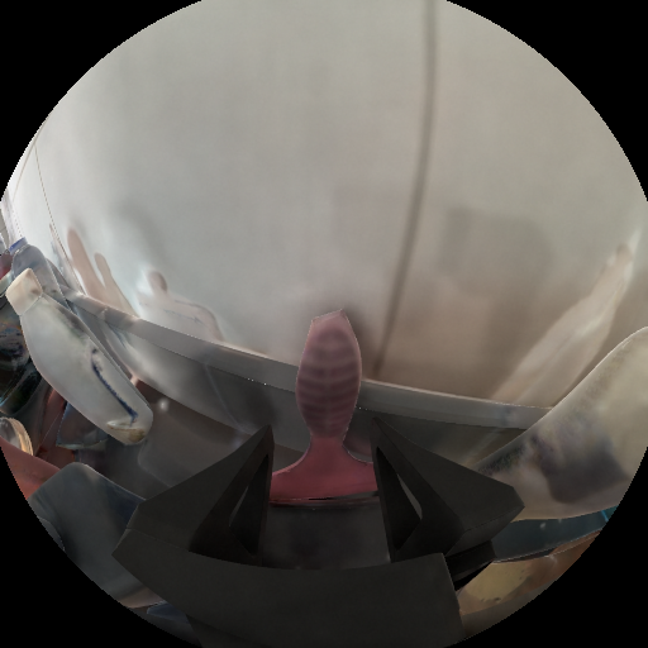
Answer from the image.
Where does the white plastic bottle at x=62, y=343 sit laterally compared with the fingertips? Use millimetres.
Around 198 mm to the left.
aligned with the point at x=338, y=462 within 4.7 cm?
no
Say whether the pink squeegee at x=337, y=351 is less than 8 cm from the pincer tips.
yes
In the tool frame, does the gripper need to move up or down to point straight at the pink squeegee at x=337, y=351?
Shift up.
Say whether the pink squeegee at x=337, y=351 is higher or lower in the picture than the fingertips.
In the picture, the pink squeegee at x=337, y=351 appears higher than the fingertips.
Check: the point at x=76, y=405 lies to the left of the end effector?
yes
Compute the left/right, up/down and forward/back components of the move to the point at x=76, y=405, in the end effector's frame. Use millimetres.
Shift 222 mm to the left, 25 mm down and 13 mm forward.
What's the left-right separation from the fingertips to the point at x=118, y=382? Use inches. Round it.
8 in to the left.
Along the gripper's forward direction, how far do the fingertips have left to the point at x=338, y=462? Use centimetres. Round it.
Something like 3 cm.
